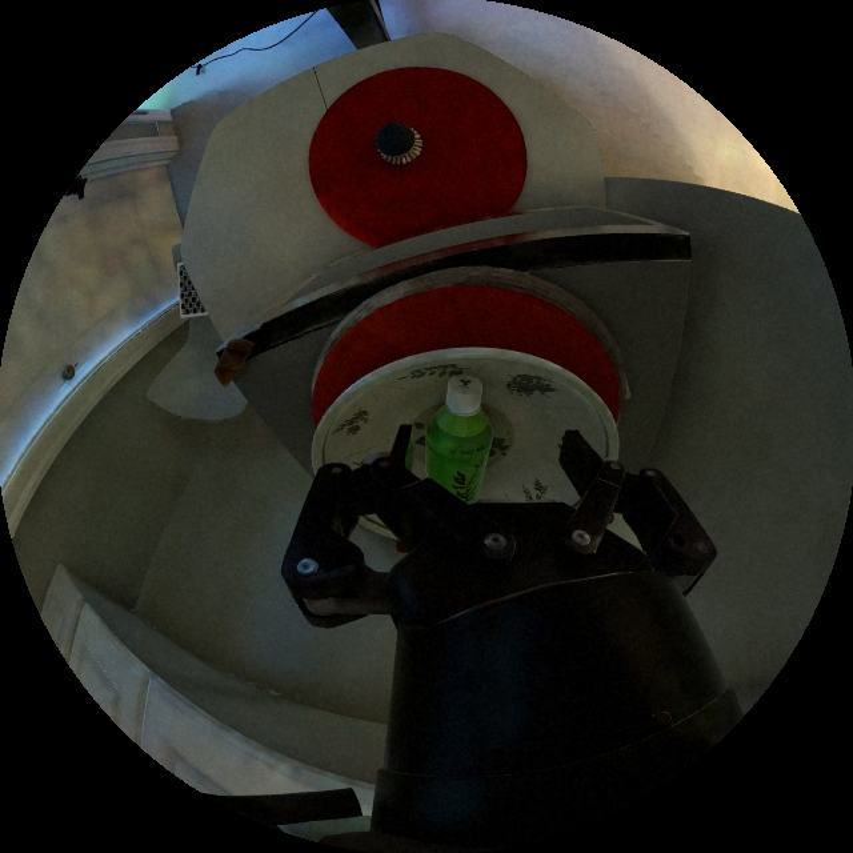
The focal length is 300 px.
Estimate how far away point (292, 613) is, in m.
0.499
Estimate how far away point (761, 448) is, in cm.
16.3
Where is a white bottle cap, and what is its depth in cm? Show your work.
Position in the image: (467, 397)
Endpoints: (447, 391), (482, 391)
Size in pixels = 482 - 447 = 35 px
Physical size ≈ 2.9 cm
Depth = focal length × physical size / size in pixels = 300 × 2.9 / 35 = 24.9 cm
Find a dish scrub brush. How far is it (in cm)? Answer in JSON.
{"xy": [395, 141], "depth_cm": 28.1}
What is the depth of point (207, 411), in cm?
72.4
